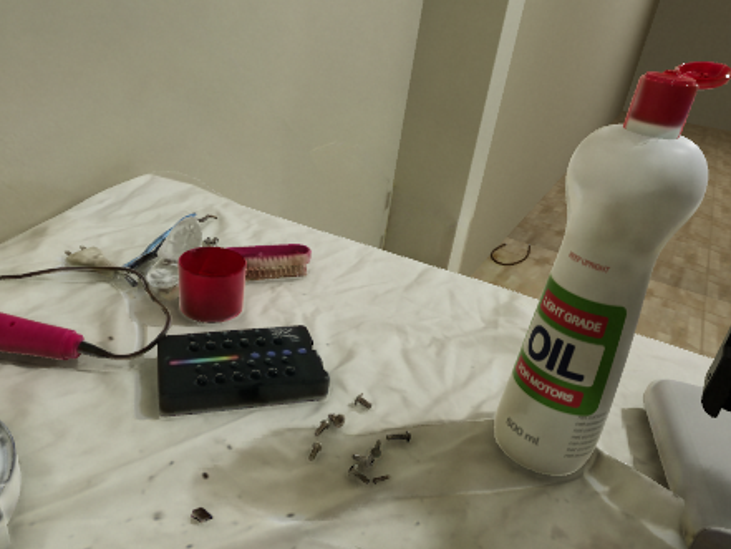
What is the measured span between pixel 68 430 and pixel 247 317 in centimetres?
18.0

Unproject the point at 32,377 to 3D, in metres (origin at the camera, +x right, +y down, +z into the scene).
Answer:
(-0.230, 0.071, 0.392)

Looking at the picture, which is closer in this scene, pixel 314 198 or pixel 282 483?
pixel 282 483

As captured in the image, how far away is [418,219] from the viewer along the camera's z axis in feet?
4.984

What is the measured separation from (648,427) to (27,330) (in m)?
0.451

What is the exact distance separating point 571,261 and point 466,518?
0.157 metres

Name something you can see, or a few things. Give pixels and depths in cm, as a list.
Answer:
- red cup [211, 271]: 51.7 cm
- white bottle [551, 427]: 36.9 cm
- black rectangular box [213, 357]: 41.1 cm

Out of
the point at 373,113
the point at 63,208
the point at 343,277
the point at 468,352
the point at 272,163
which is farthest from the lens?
the point at 373,113

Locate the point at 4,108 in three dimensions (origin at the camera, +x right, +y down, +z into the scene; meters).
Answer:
(-0.349, -0.161, 0.548)

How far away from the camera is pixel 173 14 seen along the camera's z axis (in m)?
0.702

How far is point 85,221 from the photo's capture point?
618 millimetres

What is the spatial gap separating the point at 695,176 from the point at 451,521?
8.67 inches

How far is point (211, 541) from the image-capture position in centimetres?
30.5

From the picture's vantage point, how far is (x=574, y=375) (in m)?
0.355

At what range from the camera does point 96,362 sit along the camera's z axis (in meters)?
0.417

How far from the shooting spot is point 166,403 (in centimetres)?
37.3

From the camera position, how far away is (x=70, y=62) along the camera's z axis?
0.597 meters

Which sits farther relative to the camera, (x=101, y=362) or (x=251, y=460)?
(x=101, y=362)
